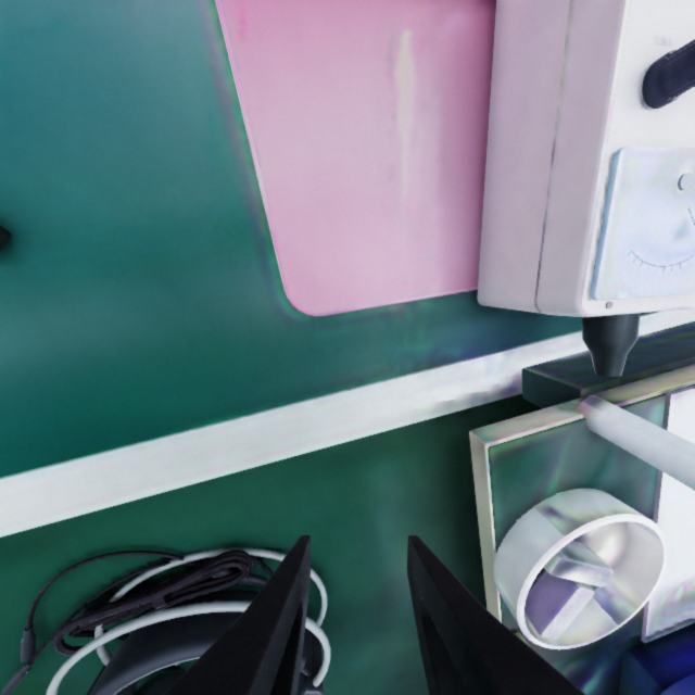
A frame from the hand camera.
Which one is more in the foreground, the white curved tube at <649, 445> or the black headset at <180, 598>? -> The white curved tube
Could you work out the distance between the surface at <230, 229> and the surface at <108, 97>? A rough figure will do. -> Approximately 8 centimeters
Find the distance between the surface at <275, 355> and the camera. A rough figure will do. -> Approximately 16 centimeters
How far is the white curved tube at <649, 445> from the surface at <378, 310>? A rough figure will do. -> Approximately 15 centimeters
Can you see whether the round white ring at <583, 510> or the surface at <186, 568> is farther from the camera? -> The surface at <186, 568>
